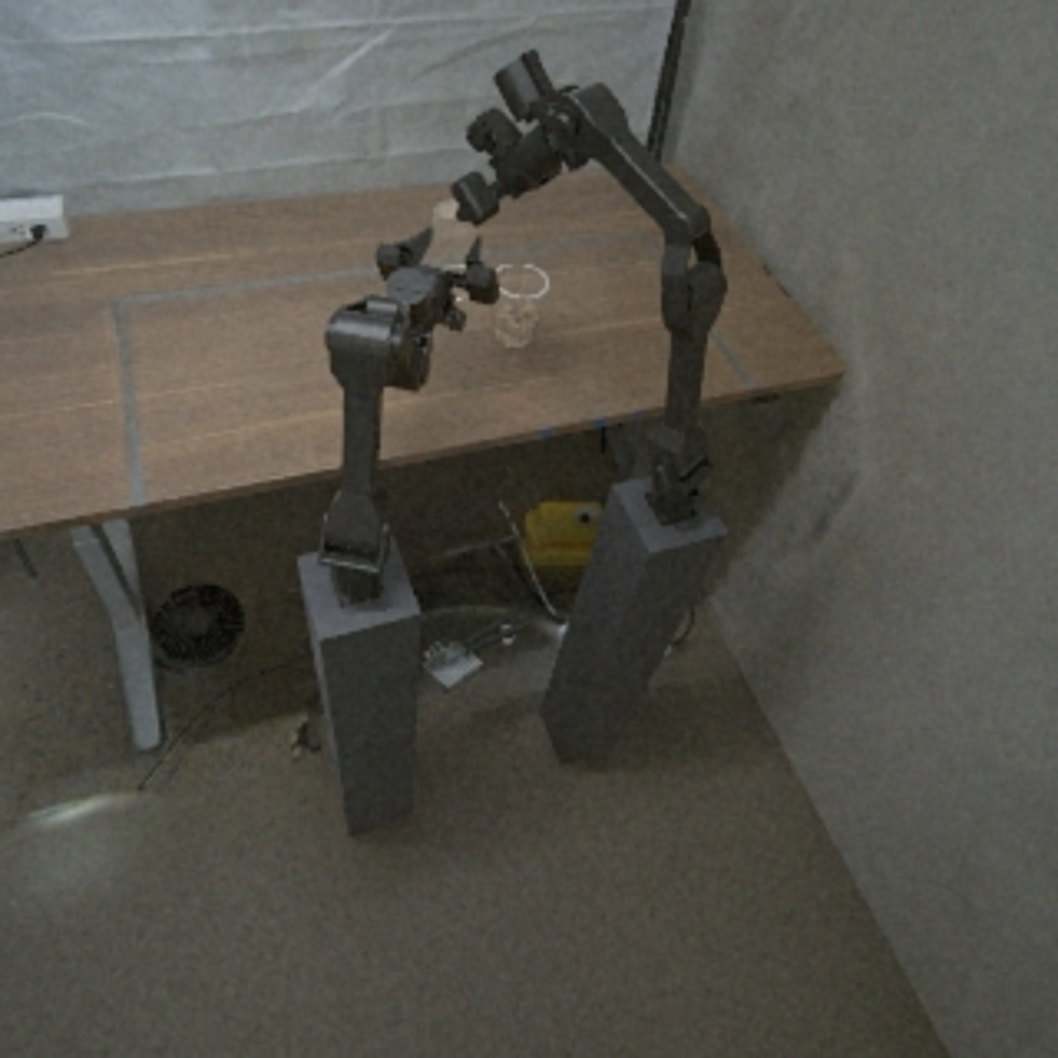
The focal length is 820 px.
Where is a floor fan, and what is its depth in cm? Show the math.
Position in the image: (193, 636)
Edges: (198, 586), (198, 667)
Size in pixels = 667 − 586 = 81 px
Real size ≈ 19.9 cm
Depth = focal length × real size / size in pixels = 820 × 19.9 / 81 = 201.5 cm
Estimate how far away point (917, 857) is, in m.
1.641
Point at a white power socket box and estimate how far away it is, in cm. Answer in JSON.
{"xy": [1, 226], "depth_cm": 146.0}
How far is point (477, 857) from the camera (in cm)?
178.5
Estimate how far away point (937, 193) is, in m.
1.310
